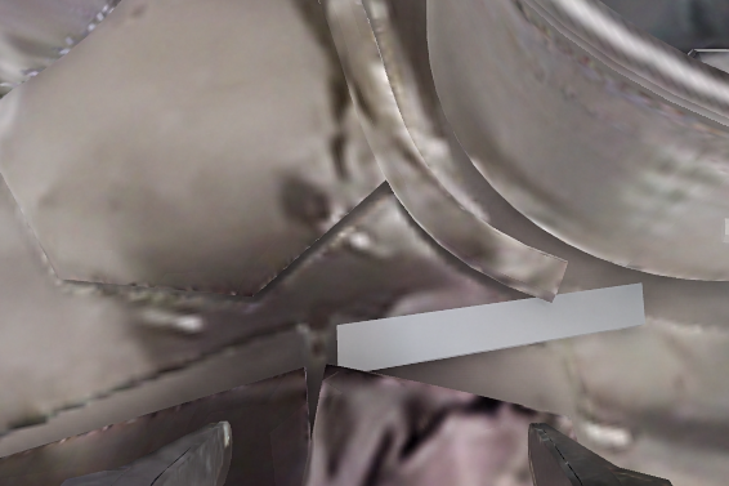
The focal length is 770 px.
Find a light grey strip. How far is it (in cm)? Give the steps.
Position in the image: (539, 324)
Endpoints: (337, 350), (643, 306)
Size in pixels = √((643 − 337)² + (350 − 306)²) = 309 px
True size ≈ 8.0 cm
Depth = focal length × true size / size in pixels = 770 × 8.0 / 309 = 19.9 cm
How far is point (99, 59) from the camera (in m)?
0.21
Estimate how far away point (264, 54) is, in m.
0.21
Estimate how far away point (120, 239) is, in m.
0.20
